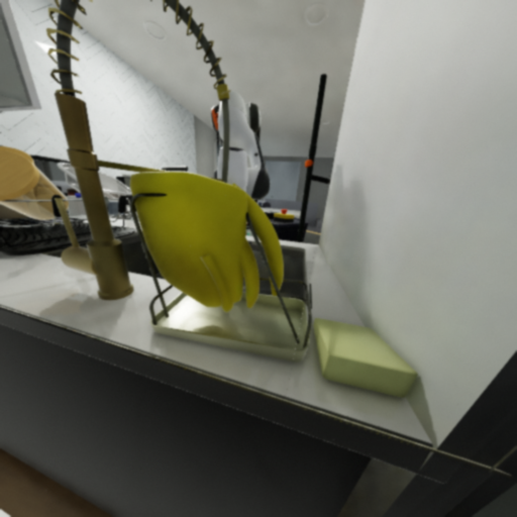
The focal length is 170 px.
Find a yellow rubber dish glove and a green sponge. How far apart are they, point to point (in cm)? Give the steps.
Yellow rubber dish glove: pixel (219, 249), depth: about 17.8 cm
Green sponge: pixel (359, 346), depth: about 18.2 cm
Offset in the image plane: about 18.5 cm
Depth offset = 18.2 - 17.8 = 0.4 cm
Straight-line distance = sqrt(offset in the image plane^2 + depth offset^2) = sqrt(18.5^2 + 0.4^2) = 18.5 cm
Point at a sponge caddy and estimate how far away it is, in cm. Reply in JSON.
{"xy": [237, 329], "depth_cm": 22.5}
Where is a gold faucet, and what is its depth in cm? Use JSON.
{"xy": [99, 254], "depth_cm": 24.4}
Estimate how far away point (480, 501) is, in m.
0.13
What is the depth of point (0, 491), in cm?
63.2
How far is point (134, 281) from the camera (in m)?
0.33
